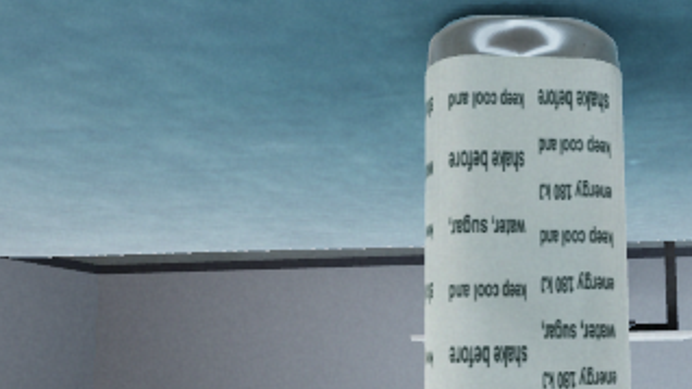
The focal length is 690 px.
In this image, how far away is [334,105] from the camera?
11.30 inches

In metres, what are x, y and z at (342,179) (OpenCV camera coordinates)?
(0.002, -0.007, 0.396)

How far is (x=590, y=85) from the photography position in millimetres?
190

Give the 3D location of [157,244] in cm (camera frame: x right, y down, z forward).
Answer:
(-14.9, 4.7, 63.2)

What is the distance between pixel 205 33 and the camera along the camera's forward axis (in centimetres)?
23.6

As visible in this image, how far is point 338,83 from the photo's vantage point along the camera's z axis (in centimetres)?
26.5

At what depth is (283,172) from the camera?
1.276 ft

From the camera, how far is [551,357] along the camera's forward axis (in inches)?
6.83

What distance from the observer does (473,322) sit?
0.587 feet

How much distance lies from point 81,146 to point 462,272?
23.6 centimetres

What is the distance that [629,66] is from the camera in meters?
0.229

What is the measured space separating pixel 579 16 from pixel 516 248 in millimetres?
74

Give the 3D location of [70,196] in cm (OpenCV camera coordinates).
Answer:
(-15.6, 0.6, 46.6)

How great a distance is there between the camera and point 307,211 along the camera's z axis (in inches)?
19.00
